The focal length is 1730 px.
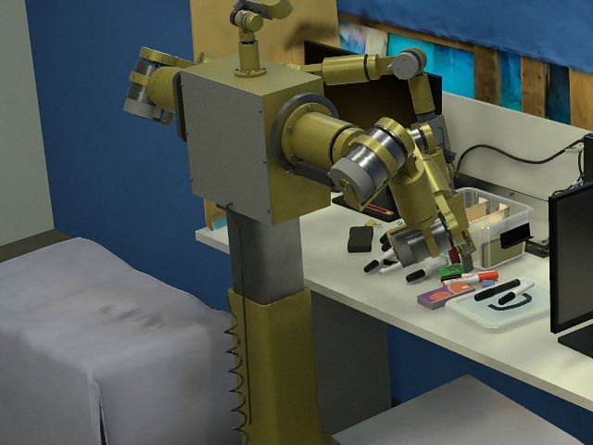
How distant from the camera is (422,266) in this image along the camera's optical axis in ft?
13.604

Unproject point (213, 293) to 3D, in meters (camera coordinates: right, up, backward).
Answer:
(-0.278, -0.238, -5.785)

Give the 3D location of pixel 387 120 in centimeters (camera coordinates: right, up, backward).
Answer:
(18.2, 20.2, -343.7)

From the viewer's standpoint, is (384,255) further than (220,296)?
No

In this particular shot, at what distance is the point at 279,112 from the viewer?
3.559 meters

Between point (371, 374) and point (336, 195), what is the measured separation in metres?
0.613

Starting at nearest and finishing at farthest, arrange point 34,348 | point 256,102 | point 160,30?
point 256,102, point 34,348, point 160,30

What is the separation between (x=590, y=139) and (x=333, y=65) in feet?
2.078

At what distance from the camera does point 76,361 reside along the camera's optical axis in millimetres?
4296

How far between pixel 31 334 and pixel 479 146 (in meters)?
1.253

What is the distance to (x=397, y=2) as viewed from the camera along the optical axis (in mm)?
4550

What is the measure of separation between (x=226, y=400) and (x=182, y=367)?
0.174m

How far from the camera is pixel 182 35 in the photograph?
5.487 meters

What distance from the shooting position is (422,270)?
407.2cm

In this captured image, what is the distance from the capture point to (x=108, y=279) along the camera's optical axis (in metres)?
4.838

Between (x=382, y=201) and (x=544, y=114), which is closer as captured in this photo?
(x=544, y=114)

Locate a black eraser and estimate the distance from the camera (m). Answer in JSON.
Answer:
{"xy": [358, 237], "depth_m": 4.291}

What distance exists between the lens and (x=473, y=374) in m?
4.783
